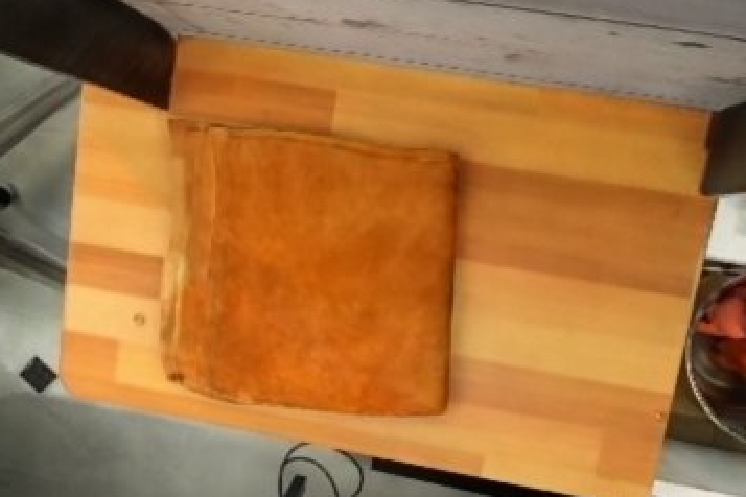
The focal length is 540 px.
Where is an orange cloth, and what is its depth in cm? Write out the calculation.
Location: (260, 257)
Edges: (167, 263), (455, 277)
Span in the image = sqrt((455 - 167)**2 + (277 - 263)**2) = 288 px
Real span ~ 18.5 cm
Distance = focal length * real span / span in the image = 540 * 18.5 / 288 = 34.7 cm
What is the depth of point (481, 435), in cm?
34.2
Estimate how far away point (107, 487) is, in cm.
101.9
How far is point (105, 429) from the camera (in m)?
1.008
